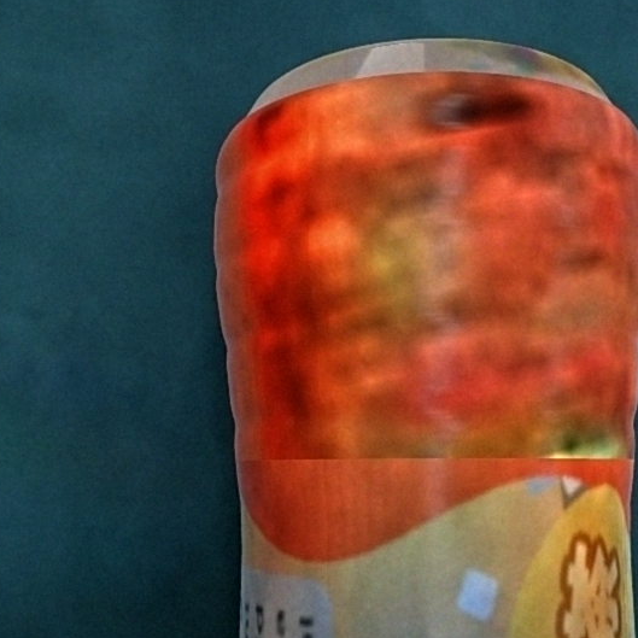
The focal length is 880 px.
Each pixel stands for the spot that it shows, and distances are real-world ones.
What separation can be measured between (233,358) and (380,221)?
32 millimetres

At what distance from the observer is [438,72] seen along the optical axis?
0.108 m

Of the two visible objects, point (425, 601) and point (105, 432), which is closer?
point (425, 601)

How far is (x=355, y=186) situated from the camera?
107 mm

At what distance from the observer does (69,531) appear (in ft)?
0.496

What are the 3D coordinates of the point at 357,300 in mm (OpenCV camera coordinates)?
(5, -2, 106)

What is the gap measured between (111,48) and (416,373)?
98 mm

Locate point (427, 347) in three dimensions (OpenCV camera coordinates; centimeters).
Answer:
(1.3, 0.3, 10.3)

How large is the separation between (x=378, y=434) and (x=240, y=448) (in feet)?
0.084

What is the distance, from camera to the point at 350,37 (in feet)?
0.577

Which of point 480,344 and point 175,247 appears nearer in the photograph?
point 480,344

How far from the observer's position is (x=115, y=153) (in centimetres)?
16.3

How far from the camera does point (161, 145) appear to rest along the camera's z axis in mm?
165

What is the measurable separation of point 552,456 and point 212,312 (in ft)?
0.251

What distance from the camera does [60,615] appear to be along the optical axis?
0.488 feet

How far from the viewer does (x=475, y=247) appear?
0.103m
